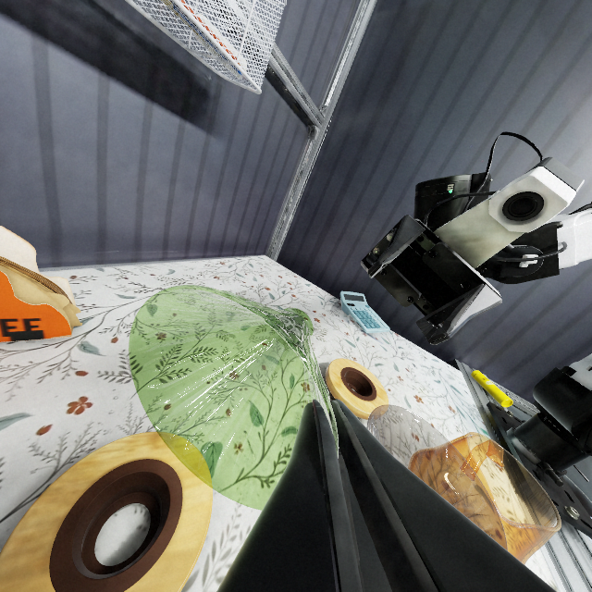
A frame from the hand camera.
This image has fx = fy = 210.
[request] How far is the white mesh basket at (193, 51) from where the picture was taken?
[A] 0.49 metres
[B] 0.78 metres
[C] 0.30 metres
[reply] [C] 0.30 metres
[request] How far is point (289, 135) from where the picture was taken?
[A] 1.15 metres
[B] 4.14 metres
[C] 2.18 metres
[D] 0.60 metres
[reply] [D] 0.60 metres
[request] How far is point (352, 351) from where the picture was taken?
[A] 0.44 metres
[B] 0.25 metres
[reply] [A] 0.44 metres
